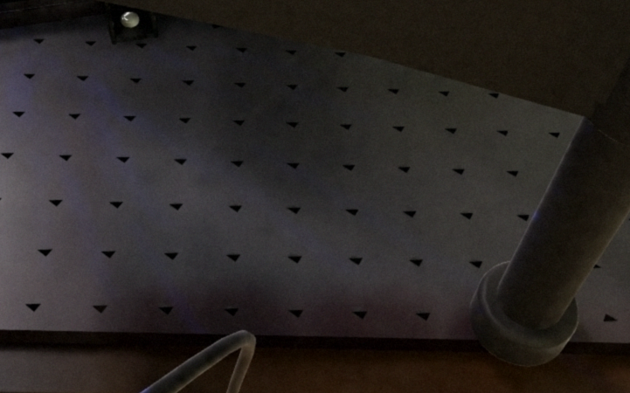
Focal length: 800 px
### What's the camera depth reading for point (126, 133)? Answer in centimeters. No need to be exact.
~43 cm

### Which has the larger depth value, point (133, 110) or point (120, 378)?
Point (133, 110)

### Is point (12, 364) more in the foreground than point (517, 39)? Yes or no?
No

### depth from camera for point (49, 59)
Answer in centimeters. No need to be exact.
~46 cm

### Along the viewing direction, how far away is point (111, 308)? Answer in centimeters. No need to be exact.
~36 cm

